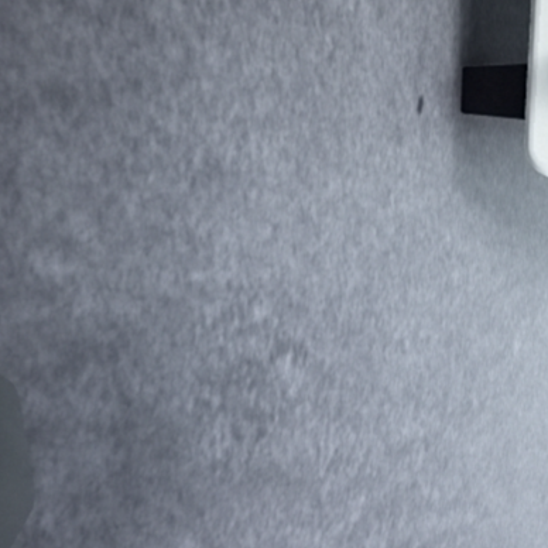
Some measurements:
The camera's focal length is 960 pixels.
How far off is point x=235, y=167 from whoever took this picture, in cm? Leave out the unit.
17.6
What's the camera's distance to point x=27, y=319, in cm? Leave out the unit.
13.7
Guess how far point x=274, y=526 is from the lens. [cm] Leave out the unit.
20.2
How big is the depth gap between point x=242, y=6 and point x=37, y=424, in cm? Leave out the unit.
3.3
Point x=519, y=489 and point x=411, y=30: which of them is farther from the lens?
point x=519, y=489
